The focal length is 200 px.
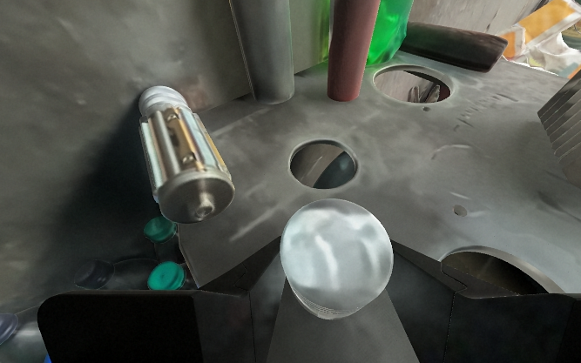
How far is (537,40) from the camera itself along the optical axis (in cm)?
73.0

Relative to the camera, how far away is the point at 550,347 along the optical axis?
0.031 meters

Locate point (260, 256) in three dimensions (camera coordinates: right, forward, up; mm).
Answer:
(-11, 79, -29)

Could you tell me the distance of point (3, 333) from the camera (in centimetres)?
21.3

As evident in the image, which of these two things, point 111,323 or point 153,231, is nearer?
point 111,323

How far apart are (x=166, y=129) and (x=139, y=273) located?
0.755 ft

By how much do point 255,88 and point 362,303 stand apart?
230mm

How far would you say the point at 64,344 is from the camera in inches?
1.53

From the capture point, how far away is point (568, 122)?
0.514 ft

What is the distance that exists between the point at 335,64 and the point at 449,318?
0.726ft

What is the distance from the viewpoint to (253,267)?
7.0 cm

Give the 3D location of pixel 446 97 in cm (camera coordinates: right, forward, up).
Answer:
(50.0, 62.5, 26.9)

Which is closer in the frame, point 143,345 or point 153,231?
point 143,345

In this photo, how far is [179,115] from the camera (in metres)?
0.170

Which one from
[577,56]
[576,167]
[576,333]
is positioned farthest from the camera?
[577,56]

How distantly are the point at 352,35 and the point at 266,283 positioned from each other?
0.211 m

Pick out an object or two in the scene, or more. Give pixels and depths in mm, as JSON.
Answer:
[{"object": "grey tube", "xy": [271, 48], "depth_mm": 197}, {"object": "brown rod", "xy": [453, 46], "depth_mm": 256}, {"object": "dusty red tube", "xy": [350, 50], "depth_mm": 192}]

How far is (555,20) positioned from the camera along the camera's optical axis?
27.45 inches
